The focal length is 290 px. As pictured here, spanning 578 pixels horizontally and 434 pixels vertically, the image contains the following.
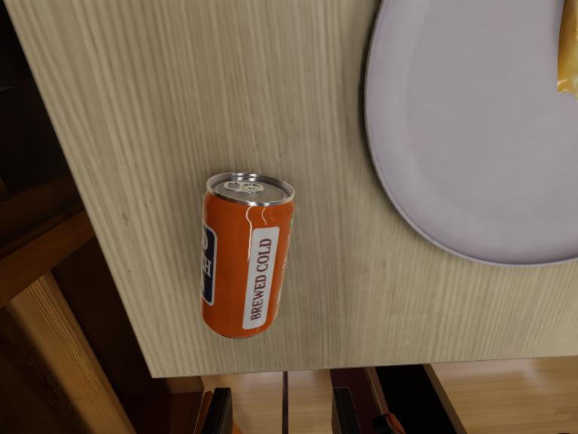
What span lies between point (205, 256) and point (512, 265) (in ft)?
0.734

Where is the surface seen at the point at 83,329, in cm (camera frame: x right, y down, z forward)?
(-72.2, 39.6, 101.4)

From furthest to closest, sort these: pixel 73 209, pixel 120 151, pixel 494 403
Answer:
1. pixel 494 403
2. pixel 73 209
3. pixel 120 151

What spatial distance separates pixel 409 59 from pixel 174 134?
156 millimetres

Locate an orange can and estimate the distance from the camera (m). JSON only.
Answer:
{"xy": [230, 217], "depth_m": 0.157}

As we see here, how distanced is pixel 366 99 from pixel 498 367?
1.658 metres

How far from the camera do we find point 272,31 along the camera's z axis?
170 millimetres

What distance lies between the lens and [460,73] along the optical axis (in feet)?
0.579

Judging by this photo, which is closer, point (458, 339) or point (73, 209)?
point (458, 339)

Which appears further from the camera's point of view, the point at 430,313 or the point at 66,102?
the point at 430,313

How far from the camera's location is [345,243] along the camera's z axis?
22.9cm

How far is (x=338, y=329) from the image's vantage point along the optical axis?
266mm

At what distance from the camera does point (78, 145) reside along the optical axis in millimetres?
196

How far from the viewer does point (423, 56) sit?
17.4 centimetres

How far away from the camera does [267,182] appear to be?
0.201 meters

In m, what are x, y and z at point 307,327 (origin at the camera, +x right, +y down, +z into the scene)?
(0.017, 0.101, 0.265)

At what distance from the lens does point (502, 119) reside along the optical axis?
18.7 centimetres

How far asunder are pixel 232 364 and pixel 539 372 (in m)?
1.718
